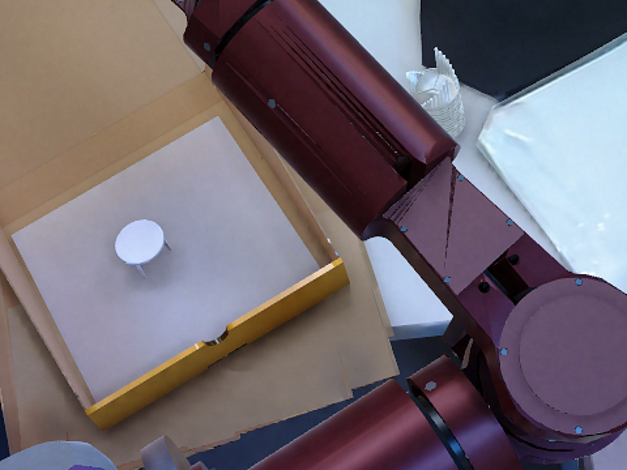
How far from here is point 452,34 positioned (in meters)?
1.22

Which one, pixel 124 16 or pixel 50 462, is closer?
pixel 50 462

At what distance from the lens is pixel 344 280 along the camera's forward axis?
3.583ft

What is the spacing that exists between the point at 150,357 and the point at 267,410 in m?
0.12

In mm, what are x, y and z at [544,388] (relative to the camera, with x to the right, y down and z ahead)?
(115, 76, 641)

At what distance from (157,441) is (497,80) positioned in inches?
23.79

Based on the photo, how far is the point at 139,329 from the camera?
111.5 centimetres

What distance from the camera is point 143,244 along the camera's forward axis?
1.12 meters

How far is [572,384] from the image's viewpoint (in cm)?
64.1

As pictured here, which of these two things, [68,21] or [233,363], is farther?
[68,21]

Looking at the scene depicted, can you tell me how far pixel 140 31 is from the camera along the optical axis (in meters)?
1.29

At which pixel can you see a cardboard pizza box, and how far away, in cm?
[84, 120], 124.8 cm

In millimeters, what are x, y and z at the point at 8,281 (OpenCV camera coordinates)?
(-266, 40, 1125)

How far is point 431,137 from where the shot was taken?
2.179ft

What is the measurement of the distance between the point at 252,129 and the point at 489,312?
1.848 feet

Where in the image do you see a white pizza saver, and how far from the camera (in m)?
[135, 236], 1.127 m

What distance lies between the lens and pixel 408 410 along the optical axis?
27.14 inches

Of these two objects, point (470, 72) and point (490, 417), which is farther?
point (470, 72)

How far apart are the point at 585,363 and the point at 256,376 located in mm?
472
